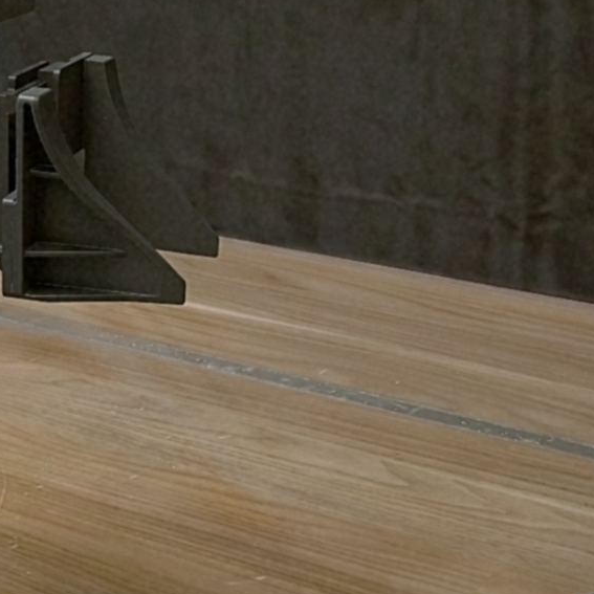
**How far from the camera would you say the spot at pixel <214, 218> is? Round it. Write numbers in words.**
one hundred thirty-five centimetres

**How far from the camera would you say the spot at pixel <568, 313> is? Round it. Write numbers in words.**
one hundred fourteen centimetres

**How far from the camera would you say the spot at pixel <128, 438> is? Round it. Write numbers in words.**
ninety-four centimetres

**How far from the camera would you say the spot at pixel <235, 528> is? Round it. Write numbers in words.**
eighty-three centimetres

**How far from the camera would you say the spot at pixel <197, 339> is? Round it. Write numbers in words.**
one hundred eleven centimetres

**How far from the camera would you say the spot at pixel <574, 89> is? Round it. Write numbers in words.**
one hundred ten centimetres

